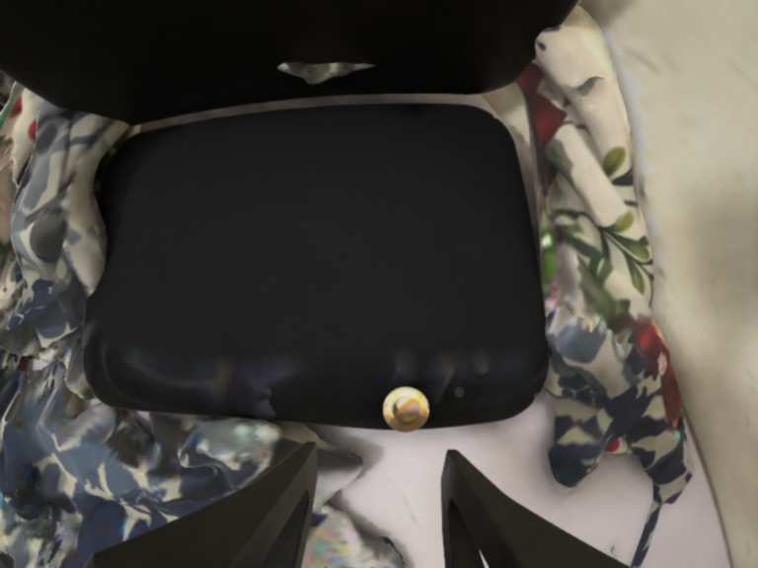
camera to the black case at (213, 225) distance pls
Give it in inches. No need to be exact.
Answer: Close to 7 in.
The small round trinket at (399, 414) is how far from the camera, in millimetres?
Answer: Roughly 142 mm from the viewpoint.
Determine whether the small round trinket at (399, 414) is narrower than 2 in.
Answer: Yes.
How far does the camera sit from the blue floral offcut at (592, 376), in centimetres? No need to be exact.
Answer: Roughly 15 cm from the viewpoint.
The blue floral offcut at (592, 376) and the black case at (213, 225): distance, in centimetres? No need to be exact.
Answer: I'd say 19 cm.
